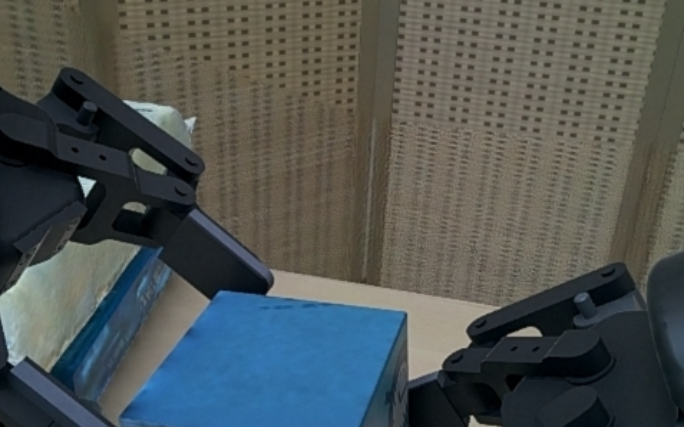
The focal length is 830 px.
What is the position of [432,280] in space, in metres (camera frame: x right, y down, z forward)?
(0.176, 0.130, 1.606)

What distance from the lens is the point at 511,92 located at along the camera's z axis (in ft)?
4.596

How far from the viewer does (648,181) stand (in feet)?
4.562

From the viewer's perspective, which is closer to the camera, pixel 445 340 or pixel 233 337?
pixel 233 337

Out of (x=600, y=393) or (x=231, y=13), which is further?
(x=231, y=13)

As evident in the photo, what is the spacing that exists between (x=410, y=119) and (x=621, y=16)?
0.387 metres

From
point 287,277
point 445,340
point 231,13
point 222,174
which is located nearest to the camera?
point 445,340

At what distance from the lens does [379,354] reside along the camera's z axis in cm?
24.4

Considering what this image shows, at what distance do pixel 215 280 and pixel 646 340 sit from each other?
143 mm

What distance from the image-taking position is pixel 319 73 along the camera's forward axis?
1.423 meters

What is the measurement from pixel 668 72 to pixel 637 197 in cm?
21.9

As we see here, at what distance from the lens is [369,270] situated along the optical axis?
5.364 feet

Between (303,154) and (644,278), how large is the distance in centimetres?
64.6

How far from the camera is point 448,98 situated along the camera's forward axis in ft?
4.721

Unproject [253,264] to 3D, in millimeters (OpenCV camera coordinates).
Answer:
(-30, 17, 284)

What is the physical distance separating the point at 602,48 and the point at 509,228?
0.360 meters

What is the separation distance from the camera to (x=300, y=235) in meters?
1.555

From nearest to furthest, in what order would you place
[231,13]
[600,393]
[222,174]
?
[600,393] < [231,13] < [222,174]

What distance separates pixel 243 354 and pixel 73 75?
11.9cm

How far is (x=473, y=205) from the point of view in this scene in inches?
59.49

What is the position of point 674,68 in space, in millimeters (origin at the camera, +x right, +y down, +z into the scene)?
(521, -228, 1303)

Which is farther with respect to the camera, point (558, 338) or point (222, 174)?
point (222, 174)

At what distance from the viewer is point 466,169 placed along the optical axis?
148.5cm
